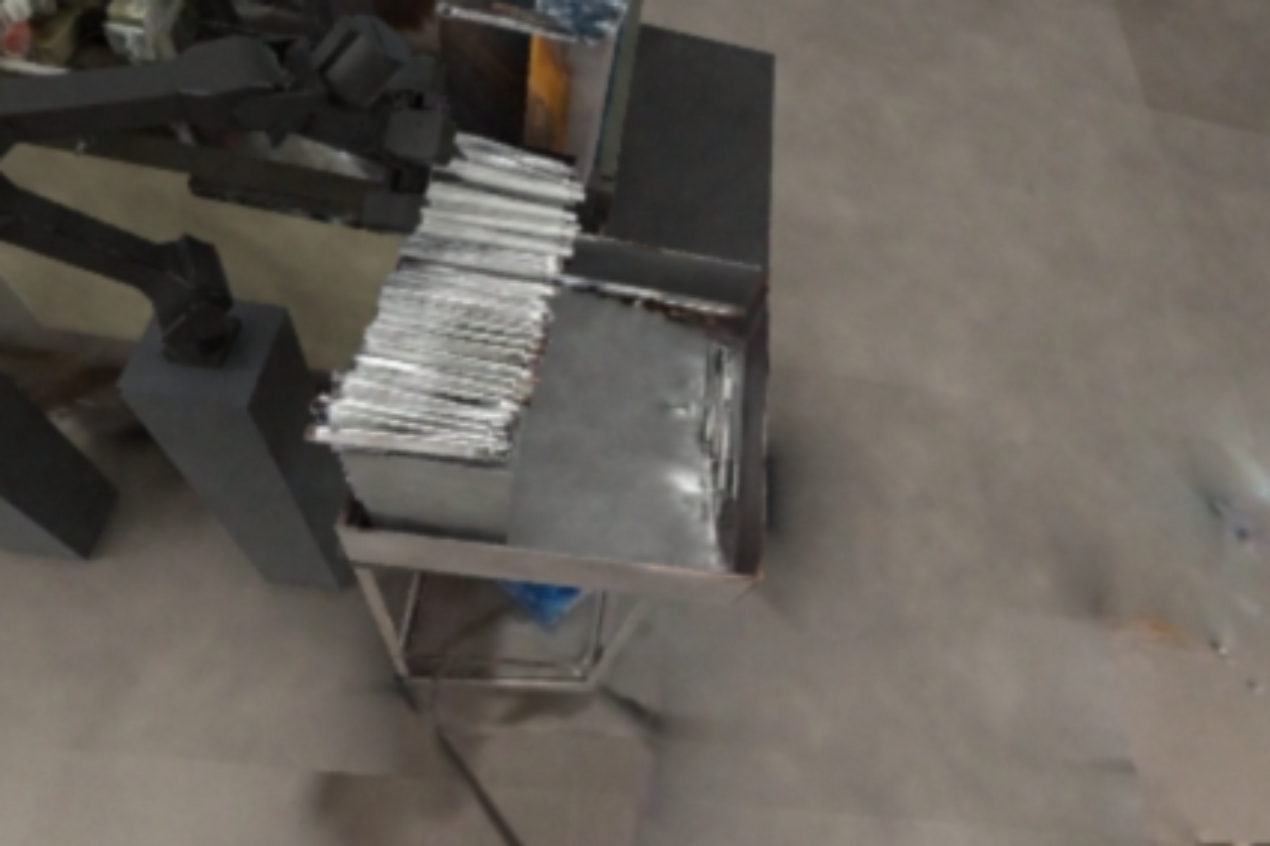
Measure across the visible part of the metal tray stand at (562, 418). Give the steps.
True span: about 46.1 cm
Edges: (543, 583), (585, 235)
Span in the image = sqrt((585 - 543)^2 + (583 - 235)^2) = 351 px
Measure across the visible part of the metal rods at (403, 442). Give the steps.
True span: about 17.1 cm
Edges: (304, 431), (509, 454)
Span in the image = sqrt((509 - 304)^2 + (454 - 431)^2) = 206 px
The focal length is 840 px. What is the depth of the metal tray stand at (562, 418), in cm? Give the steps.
Distance from the camera = focal length * true span / span in the image = 840 * 46.1 / 351 = 110.3 cm
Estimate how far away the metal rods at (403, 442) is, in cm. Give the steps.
Distance from the camera = focal length * true span / span in the image = 840 * 17.1 / 206 = 69.7 cm
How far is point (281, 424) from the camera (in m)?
1.113
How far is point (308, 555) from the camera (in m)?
1.471
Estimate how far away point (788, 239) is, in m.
2.428
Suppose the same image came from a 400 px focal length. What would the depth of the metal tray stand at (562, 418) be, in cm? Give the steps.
Distance from the camera = focal length * true span / span in the image = 400 * 46.1 / 351 = 52.5 cm
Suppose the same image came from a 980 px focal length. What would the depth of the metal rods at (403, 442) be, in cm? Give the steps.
Distance from the camera = focal length * true span / span in the image = 980 * 17.1 / 206 = 81.3 cm
